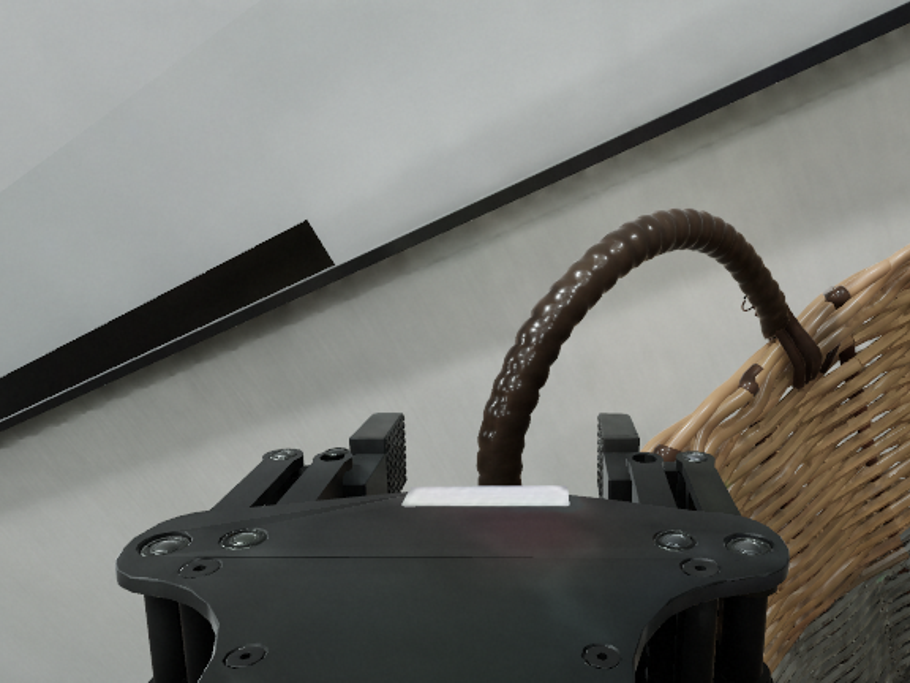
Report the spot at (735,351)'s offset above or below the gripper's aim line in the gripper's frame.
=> In gripper coordinates, the vertical correction needed to align with the spot at (735,351) is 58 millimetres down.
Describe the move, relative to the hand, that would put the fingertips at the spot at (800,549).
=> The spot at (800,549) is 108 millimetres to the right, 72 millimetres down and 86 millimetres forward.
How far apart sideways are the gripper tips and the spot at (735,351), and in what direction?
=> About 161 millimetres to the right.
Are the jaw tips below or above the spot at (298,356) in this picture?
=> In the picture, the jaw tips are below the spot at (298,356).
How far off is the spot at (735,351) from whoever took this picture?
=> Roughly 544 millimetres from the viewpoint.
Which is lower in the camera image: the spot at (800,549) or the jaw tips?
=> The spot at (800,549) is lower in the camera image.
